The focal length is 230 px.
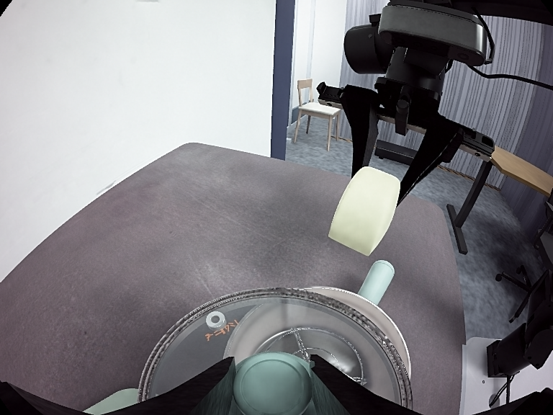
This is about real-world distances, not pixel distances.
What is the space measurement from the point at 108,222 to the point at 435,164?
0.537 m

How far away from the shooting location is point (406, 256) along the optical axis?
35.3 centimetres

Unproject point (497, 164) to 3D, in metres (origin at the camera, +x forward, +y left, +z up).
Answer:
(0.943, -1.354, 0.263)

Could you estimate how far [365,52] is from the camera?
19.8cm

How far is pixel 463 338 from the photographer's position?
0.218 metres

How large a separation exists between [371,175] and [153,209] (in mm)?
424

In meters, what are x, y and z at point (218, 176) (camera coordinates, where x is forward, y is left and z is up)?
(0.536, 0.138, 0.073)

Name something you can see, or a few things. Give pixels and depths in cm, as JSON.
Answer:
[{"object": "plain cream bun", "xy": [369, 201], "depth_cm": 14.1}]

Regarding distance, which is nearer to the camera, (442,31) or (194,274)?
(442,31)

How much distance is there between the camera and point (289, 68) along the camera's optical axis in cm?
127.9

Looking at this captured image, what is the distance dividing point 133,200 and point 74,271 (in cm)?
21.2

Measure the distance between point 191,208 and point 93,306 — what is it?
0.858 feet

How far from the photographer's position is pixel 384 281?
0.238 m

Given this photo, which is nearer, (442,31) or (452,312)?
(442,31)

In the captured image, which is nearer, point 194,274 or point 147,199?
point 194,274

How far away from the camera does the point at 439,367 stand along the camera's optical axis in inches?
7.63

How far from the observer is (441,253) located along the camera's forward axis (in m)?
0.355

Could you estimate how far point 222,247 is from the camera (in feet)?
1.183
